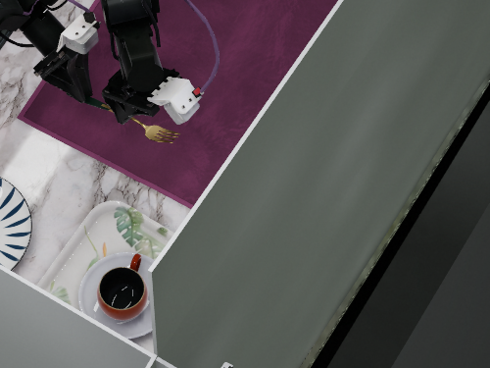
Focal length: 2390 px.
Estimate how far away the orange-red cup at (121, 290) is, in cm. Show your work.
True size: about 8.7 cm
Edges: (117, 267), (127, 319)
Size in the image = sqrt((127 - 117)^2 + (319 - 267)^2) = 53 px
Distance = focal length * true size / size in the image = 2390 * 8.7 / 53 = 392.3 cm
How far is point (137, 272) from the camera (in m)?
3.91
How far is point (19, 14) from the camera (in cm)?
380.4
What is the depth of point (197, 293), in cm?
289.9
